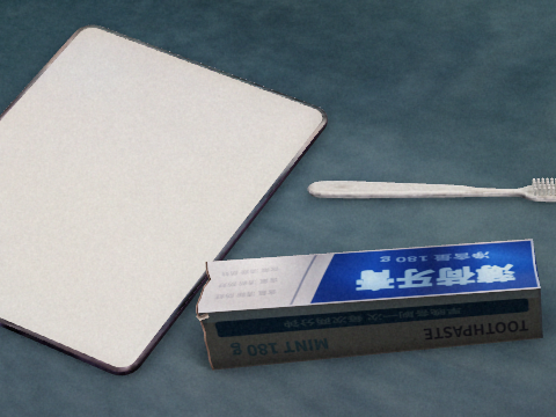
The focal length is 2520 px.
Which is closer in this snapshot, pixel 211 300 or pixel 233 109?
pixel 211 300

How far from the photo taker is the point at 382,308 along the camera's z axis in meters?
1.738

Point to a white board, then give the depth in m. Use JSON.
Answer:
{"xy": [121, 126], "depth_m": 1.911}

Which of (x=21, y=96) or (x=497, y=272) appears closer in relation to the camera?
(x=497, y=272)

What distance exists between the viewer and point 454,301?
1.740 m

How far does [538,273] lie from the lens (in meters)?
1.750

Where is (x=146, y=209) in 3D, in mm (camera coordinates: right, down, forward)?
(-97, 0, 1852)

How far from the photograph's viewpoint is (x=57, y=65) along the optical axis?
6.425ft

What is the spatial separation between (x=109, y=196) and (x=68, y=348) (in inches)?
5.79

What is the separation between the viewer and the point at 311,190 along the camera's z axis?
186.0 centimetres

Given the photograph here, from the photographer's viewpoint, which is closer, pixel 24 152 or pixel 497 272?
pixel 497 272

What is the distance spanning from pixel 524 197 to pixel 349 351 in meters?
0.198

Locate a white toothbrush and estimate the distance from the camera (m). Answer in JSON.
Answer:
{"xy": [356, 188], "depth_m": 1.859}

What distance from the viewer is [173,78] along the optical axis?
1945mm

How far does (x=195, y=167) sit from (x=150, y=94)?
0.285ft

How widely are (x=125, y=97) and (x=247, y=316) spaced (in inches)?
10.73

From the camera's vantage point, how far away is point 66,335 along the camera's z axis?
1.771 metres

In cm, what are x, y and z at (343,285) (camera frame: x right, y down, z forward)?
(4.5, 5.3, 174.3)

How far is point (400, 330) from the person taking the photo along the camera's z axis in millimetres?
1749
